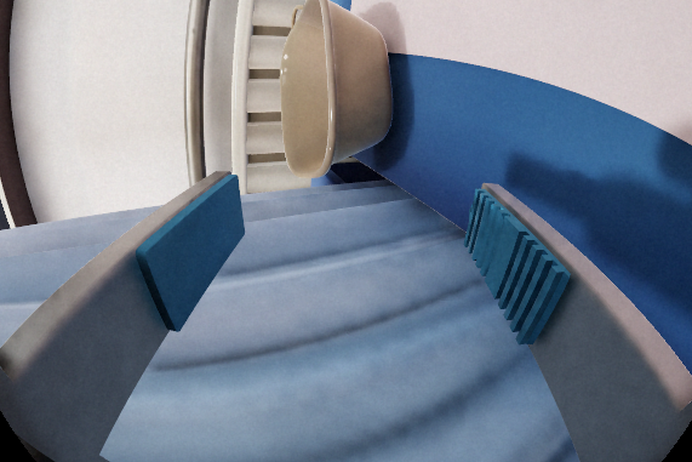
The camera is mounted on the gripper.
does the gripper need to shift left to line up with pixel (571, 57)
Yes or no? No
Should the arm shift up or down, in the image from its camera, to be aimed at the beige plastic basin seen at (354, 119)? Reply in plain English. Up.
Do I correct left or right to get aligned with pixel (547, 189)? Reply in plain English. Looks like right.
What translation of the gripper, in its own frame, lands the fingertips on pixel (83, 228)? Reply in plain English. Head 9.5 inches left, 2.0 inches down and 2.3 inches forward.
by how far is pixel (571, 57) above or below the gripper axis in the wrist cam image
Reply in plain English. Go 2.8 inches up.
